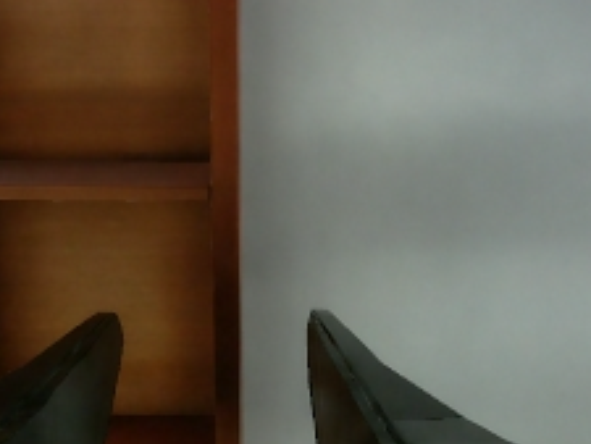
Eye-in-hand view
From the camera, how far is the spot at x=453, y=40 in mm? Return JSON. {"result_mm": 191}
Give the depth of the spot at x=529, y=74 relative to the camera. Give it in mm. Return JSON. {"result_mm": 195}
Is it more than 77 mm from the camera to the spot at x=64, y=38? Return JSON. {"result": true}
